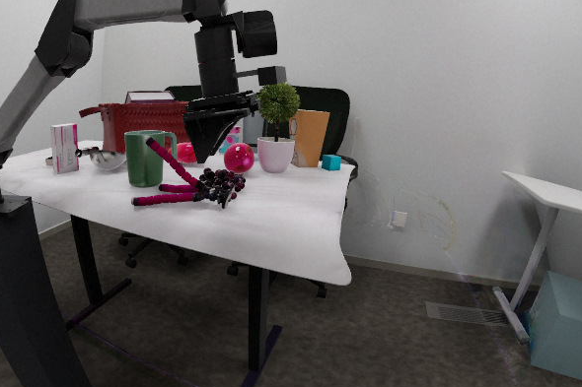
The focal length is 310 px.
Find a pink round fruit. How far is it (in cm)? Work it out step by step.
Position in the image: (241, 157)
Edge pixels: (239, 142), (239, 174)
Size in pixels = 174 - 142 = 32 px
Real size ≈ 7.5 cm
Depth = focal length * real size / size in pixels = 310 * 7.5 / 32 = 72.7 cm
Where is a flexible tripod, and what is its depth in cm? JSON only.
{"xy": [205, 192], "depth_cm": 51.2}
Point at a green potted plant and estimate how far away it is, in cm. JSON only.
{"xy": [275, 103], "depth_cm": 72.9}
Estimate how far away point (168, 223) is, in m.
0.463
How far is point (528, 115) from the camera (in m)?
1.325
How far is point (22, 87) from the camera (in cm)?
34.7
